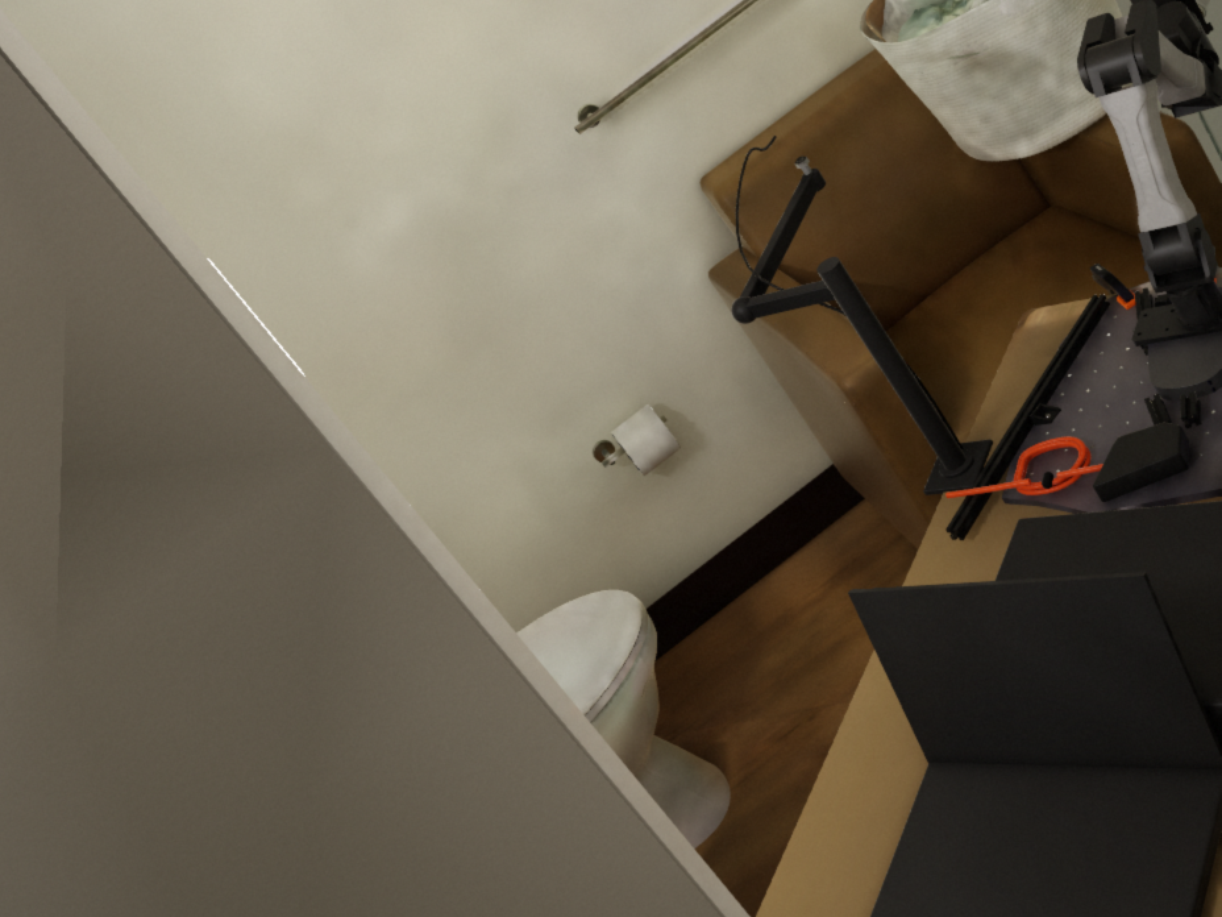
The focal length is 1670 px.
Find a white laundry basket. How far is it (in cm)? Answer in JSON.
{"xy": [1034, 65], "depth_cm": 300.1}
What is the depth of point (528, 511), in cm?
360.9
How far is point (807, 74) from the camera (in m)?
3.509
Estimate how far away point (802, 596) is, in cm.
367.2
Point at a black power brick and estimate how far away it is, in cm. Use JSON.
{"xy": [1171, 444], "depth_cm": 212.5}
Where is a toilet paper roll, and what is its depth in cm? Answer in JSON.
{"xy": [641, 435], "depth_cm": 350.8}
